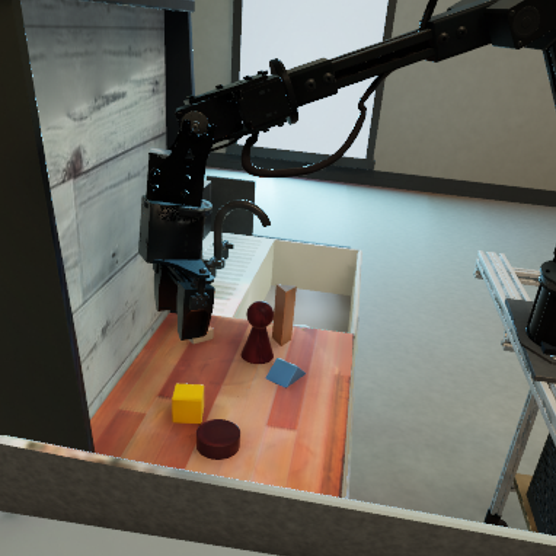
the dark red cylinder near (223, 441) camera range (cm):
51
the yellow cube near (187, 403) compared to the elongated wooden block near (280, 328), nearer:
yellow cube
the spot at pixel (95, 495)/the spot at pixel (54, 226) farther from lens:
spot at pixel (54, 226)
the spot at pixel (173, 200) observed depth (cm):
47
the spot at pixel (293, 393) depth value (cm):
62
the yellow cube near (187, 403) to the elongated wooden block near (280, 328) straight line (cm):
19
